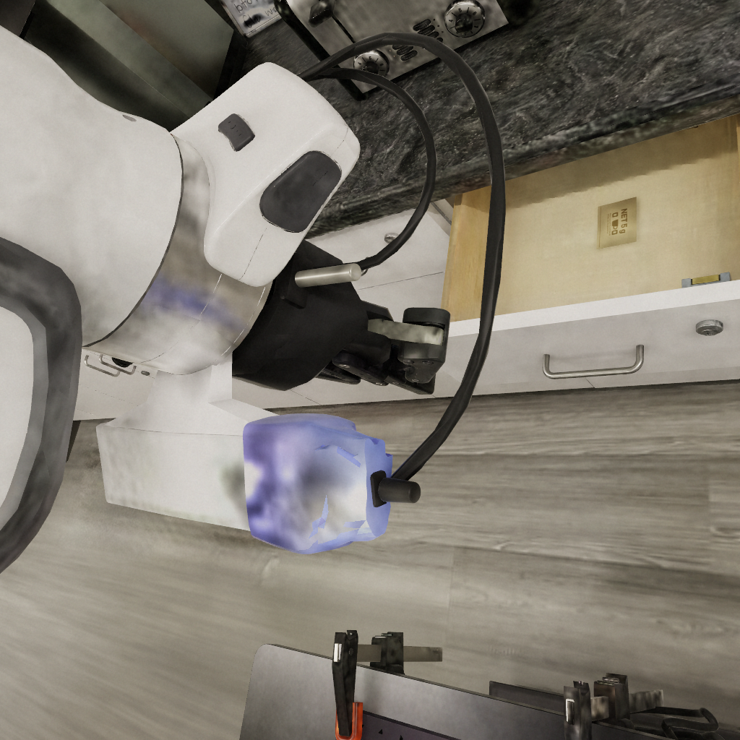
How far does the camera sit from pixel (472, 197)? A rough figure will do.
82 cm
I need to know: is the small beige packet at (617, 222) nearer the camera than pixel (720, 553) is? Return a boolean.
true
What's the camera depth reading for pixel (435, 69)? A rough figure will do.
80 cm
How much farther than pixel (460, 707) is pixel (693, 554) from the camera? A rough figure will do.
59 cm
